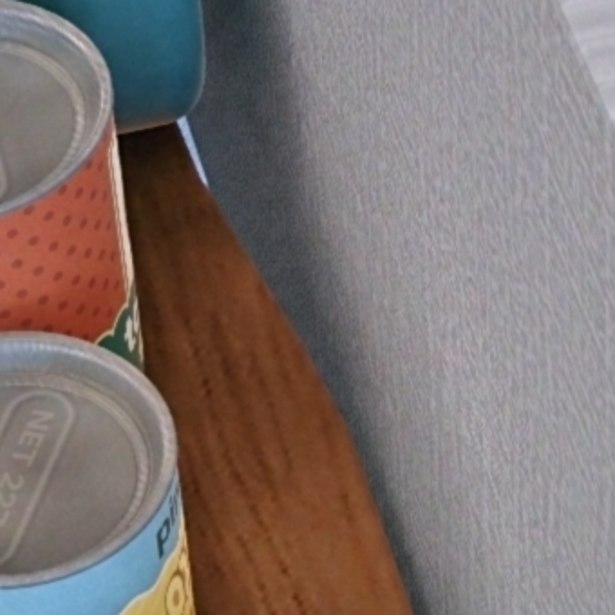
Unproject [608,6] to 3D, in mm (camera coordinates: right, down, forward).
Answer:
(43, -43, 536)

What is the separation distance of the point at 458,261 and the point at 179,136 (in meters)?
0.230

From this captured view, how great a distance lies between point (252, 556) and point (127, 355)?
0.175ft

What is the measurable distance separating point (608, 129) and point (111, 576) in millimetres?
236

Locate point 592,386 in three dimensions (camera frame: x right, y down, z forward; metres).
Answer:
(0.043, 0.012, 0.572)

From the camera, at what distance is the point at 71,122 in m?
0.780

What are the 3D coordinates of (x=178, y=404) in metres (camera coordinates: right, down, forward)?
(-0.028, 0.021, 0.827)

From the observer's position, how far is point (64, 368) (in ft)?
2.512

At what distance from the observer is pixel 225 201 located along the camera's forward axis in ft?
3.313

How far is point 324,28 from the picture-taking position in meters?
0.764

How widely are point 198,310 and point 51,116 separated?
0.081 meters

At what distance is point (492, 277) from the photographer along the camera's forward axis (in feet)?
2.086

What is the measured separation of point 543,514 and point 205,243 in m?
0.239

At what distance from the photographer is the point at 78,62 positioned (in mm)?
787

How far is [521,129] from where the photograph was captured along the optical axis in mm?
583

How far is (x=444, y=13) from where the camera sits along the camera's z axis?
2.061ft

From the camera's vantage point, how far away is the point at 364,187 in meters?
0.757

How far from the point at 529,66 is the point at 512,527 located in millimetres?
127
